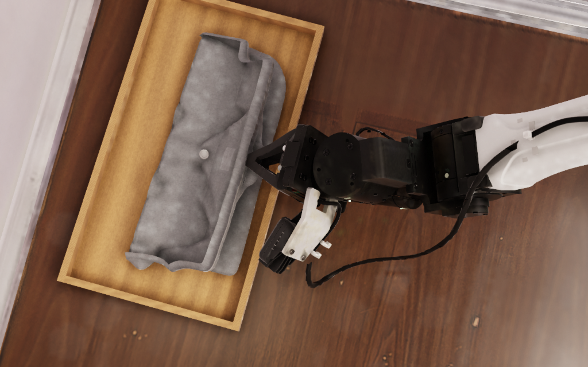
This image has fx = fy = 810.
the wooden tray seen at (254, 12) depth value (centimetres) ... 96.7
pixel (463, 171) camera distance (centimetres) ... 71.4
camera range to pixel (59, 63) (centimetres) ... 99.5
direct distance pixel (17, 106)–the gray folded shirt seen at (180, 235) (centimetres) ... 23.4
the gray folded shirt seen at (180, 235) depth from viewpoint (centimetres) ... 91.2
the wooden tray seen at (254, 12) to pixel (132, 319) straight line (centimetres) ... 38.6
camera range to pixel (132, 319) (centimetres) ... 92.4
